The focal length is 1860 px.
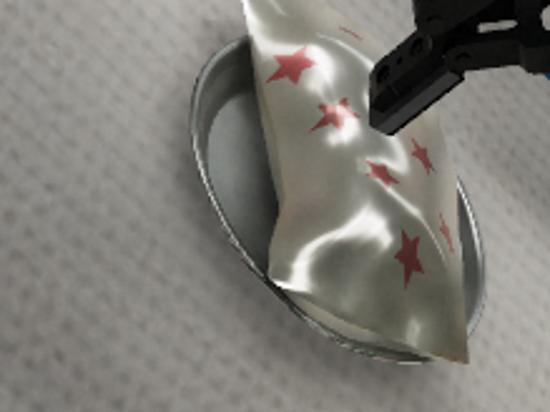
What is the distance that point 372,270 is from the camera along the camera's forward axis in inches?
24.92

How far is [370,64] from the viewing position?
686 millimetres

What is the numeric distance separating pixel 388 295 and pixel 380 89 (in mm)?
82

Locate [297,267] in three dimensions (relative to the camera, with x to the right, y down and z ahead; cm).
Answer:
(0.8, 2.1, 62.1)

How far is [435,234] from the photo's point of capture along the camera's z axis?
0.657 metres

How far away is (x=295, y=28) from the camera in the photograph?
0.687 meters

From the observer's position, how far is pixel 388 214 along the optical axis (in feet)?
2.103

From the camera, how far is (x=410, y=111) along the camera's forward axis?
1.938 feet

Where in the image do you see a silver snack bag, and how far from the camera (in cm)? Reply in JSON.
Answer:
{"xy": [367, 252], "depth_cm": 63.3}

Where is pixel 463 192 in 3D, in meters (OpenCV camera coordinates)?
(0.074, -0.005, 0.734)

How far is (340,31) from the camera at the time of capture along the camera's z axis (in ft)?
2.271

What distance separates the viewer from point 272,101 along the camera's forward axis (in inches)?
26.50

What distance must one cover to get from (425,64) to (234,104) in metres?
0.128

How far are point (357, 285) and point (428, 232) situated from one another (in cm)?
4.0
